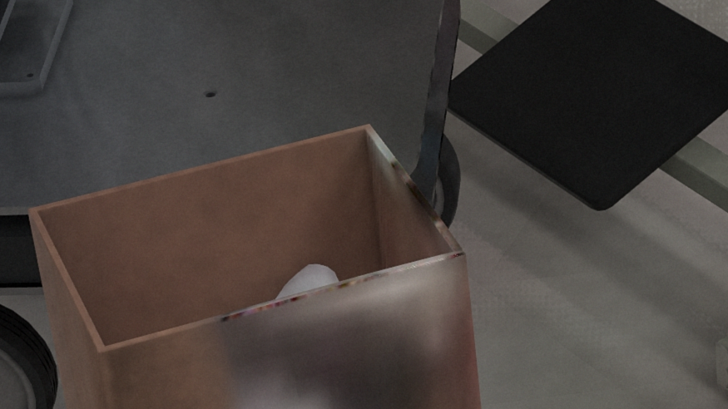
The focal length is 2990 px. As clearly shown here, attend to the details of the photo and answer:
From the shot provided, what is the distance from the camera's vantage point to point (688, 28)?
304.2cm

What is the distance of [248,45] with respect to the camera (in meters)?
2.675

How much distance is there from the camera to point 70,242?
7.627 feet

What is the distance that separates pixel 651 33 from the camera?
3.057 metres

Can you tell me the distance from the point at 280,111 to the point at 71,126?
0.182 metres

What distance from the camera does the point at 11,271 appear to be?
2.542 metres

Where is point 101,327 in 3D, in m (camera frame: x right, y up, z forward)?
(-0.209, -0.098, 2.374)

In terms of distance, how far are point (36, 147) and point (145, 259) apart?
26.0 centimetres

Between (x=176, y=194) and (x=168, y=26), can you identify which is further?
(x=168, y=26)

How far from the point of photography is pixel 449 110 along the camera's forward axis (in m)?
3.095

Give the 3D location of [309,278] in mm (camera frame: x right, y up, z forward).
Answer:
(-42, -58, 2312)

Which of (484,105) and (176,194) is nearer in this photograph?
(176,194)

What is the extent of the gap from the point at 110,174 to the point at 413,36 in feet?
1.042

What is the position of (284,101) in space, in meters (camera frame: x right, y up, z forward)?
(-0.068, 0.090, 2.591)

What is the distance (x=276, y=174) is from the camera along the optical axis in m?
2.342

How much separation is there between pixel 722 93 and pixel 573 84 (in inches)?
6.53

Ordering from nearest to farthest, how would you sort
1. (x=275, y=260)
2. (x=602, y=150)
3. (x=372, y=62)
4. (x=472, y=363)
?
(x=472, y=363), (x=275, y=260), (x=372, y=62), (x=602, y=150)

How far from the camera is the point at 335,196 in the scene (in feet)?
7.769

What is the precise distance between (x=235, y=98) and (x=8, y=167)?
0.208 metres

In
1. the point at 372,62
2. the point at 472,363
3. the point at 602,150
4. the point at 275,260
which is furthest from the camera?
the point at 602,150

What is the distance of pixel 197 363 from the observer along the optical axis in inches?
85.40

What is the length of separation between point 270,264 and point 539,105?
71.9 cm

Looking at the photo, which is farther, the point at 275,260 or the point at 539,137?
the point at 539,137
